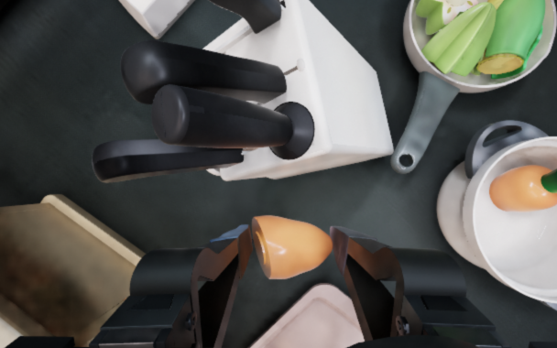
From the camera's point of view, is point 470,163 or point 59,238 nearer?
point 470,163

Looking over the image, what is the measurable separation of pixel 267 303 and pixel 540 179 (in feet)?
0.818

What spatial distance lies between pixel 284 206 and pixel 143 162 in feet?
0.522

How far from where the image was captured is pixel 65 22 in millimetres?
245

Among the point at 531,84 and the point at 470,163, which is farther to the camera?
the point at 531,84

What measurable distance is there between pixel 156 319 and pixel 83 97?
267mm

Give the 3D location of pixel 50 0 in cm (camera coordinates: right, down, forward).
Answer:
(-23.6, -18.1, 24.6)

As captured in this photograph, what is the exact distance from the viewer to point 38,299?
0.481 feet

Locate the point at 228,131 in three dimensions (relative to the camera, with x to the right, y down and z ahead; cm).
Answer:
(-1.3, -1.1, 6.2)

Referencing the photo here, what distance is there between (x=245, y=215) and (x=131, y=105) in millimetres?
159

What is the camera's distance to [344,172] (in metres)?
0.222

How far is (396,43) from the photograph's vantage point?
22.2 centimetres

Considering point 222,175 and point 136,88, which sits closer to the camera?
point 136,88

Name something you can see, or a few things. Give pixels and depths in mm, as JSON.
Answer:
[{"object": "orange rounded cone", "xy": [288, 247], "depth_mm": 123}, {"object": "black-handled utensil", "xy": [189, 121], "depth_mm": 52}]

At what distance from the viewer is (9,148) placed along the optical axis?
0.802 ft

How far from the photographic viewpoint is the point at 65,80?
24.3cm

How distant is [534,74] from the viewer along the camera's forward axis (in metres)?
0.213

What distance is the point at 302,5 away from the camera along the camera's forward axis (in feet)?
0.311
